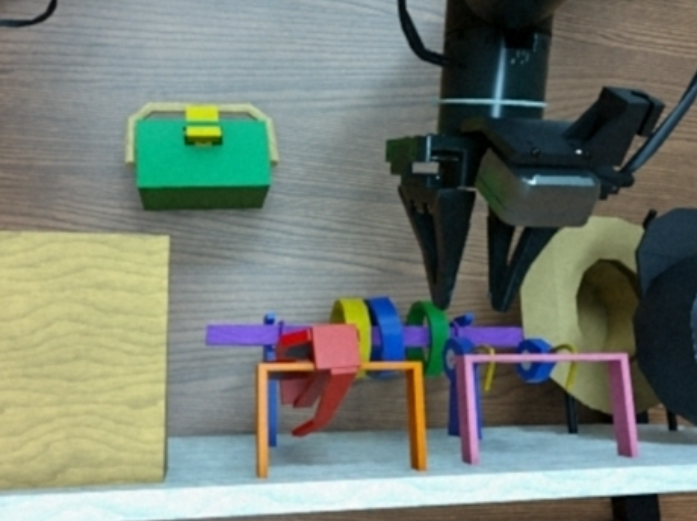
Am I right that the green box is wider than 300 millimeters? Reply YES or NO.

NO

How far do you reckon the green box at (195, 175) is from the bar at (241, 337), in mm?

Approximately 148 millimeters.

